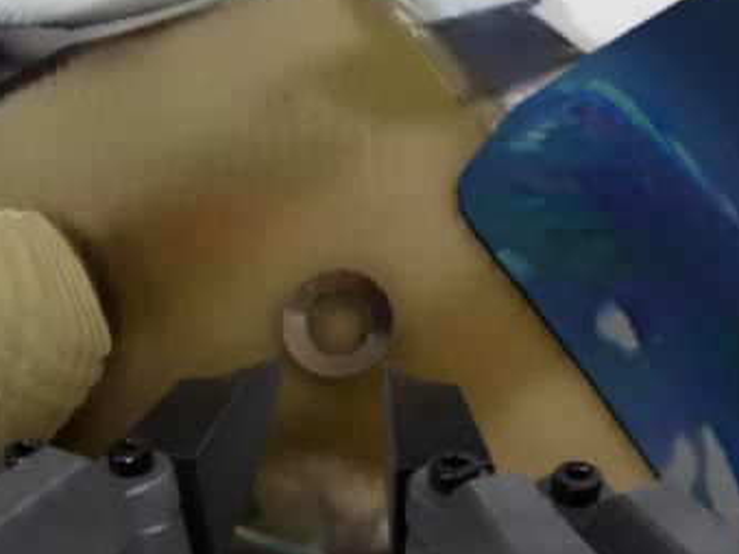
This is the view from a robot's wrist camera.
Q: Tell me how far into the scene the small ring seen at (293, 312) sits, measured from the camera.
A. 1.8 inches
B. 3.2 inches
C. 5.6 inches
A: C
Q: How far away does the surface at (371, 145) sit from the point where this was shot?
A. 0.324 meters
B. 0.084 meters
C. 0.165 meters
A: C
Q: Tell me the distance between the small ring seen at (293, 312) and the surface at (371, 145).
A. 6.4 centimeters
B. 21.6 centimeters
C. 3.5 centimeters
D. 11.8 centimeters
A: A
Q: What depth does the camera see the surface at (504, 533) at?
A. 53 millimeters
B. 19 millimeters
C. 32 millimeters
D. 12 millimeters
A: C
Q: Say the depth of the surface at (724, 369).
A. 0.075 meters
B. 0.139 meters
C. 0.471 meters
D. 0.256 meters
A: B
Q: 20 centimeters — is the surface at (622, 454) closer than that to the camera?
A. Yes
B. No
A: A
